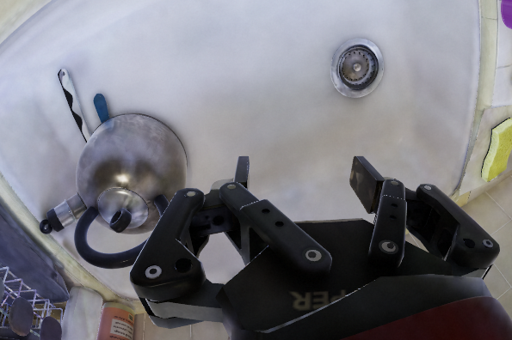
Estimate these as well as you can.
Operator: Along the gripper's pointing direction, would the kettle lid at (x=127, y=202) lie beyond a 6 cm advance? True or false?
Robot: true
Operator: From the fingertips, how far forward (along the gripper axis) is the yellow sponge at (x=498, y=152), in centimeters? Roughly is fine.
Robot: Measured along the approach axis, the fingertips are short of the yellow sponge at (x=498, y=152) by 14 cm.
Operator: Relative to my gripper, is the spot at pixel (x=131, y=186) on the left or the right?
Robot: For alignment with the spot at pixel (x=131, y=186), the direction of travel is left.
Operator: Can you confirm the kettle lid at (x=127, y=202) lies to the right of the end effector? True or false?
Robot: false
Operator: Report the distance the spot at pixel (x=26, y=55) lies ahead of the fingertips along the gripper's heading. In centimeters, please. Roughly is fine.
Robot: Counting only the direction the gripper points, the spot at pixel (x=26, y=55) is ahead of the jaw tips by 9 cm.
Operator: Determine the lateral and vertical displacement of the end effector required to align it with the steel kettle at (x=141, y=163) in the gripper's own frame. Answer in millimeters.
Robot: Aligning the claw with the steel kettle at (x=141, y=163) in the gripper's frame takes 184 mm to the left and 61 mm down.
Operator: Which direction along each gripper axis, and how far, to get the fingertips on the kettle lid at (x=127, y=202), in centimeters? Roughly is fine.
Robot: The TCP reaches the kettle lid at (x=127, y=202) after a tool-frame translation of 20 cm to the left, 10 cm down and 11 cm forward.
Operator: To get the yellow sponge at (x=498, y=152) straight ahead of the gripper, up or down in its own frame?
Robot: In the end effector's frame, pointing straight at the yellow sponge at (x=498, y=152) requires the gripper to move down.
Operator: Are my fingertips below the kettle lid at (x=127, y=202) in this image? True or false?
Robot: False.
